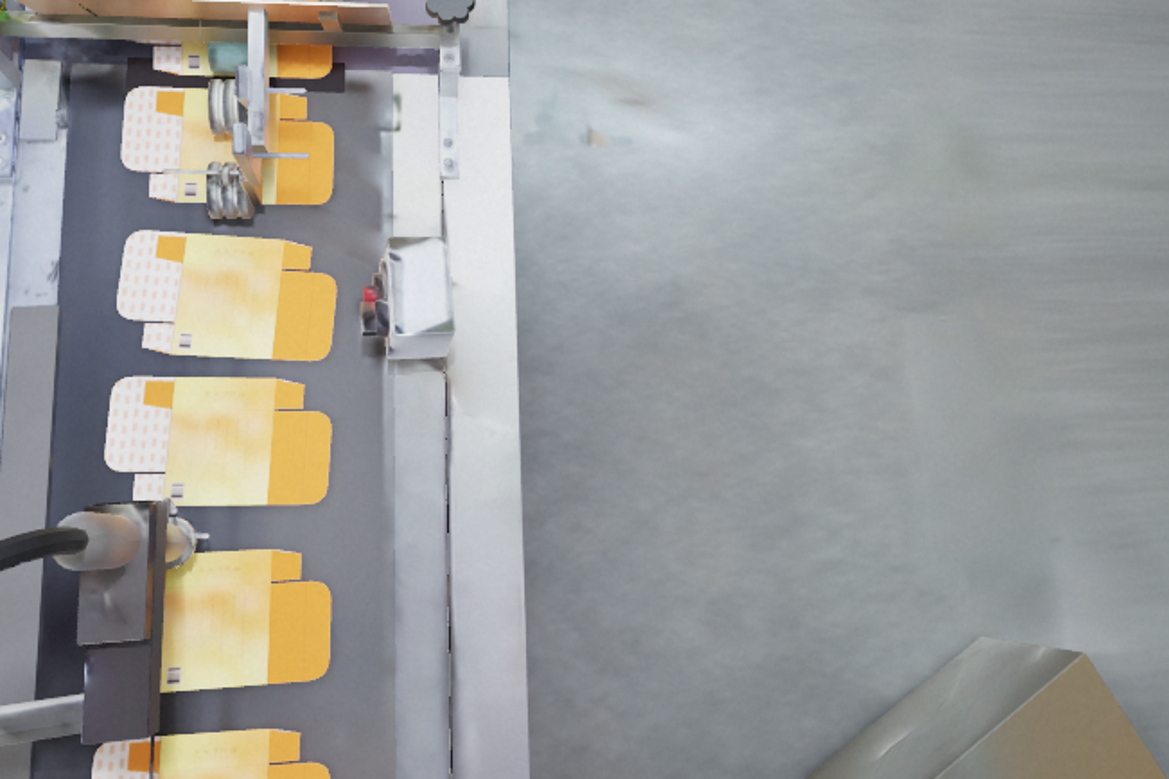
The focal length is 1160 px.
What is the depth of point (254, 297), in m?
1.142
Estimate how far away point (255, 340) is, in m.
1.133
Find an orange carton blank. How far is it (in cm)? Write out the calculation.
Position in the image: (180, 438)
Opposite edges: (218, 376), (218, 505)
Apparent size = 505 − 376 = 129 px
True size ≈ 12.2 cm
Depth = focal length × true size / apparent size = 1160 × 12.2 / 129 = 109.7 cm
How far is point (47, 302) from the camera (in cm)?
110.1
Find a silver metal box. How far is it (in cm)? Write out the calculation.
Position in the image: (399, 279)
Opposite edges: (407, 236), (407, 358)
Apparent size = 358 − 236 = 122 px
True size ≈ 11.6 cm
Depth = focal length × true size / apparent size = 1160 × 11.6 / 122 = 110.3 cm
